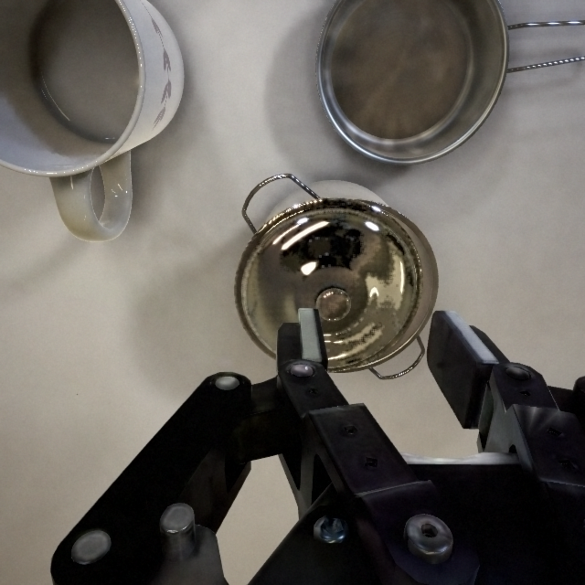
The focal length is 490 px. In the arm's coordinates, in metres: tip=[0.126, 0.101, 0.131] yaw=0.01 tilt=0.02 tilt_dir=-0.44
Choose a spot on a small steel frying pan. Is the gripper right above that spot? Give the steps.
Small steel frying pan: at (437, 66)
Where the gripper would land: (342, 266)
Offset right in the image ≈ 0.058 m
Offset up in the image ≈ 0.089 m
Image right, in the arm's axes = (cos(yaw), sin(yaw)) = (cos(0.01), sin(0.01)) = (1.000, 0.010)
Image up, in the arm's axes = (-sin(yaw), cos(yaw)) = (-0.010, 1.000)
Move = offset right × image right + offset up × image up = 0.058 × (1.000, 0.010) + 0.089 × (-0.010, 1.000) = (0.057, 0.090) m
Target = tip + move = (0.126, 0.101) + (0.057, 0.090) = (0.183, 0.191) m
Length of the move = √(0.057² + 0.090²) = 0.107 m
Lined up (within 0.02 m)? 0.107 ≥ 0.02, so no
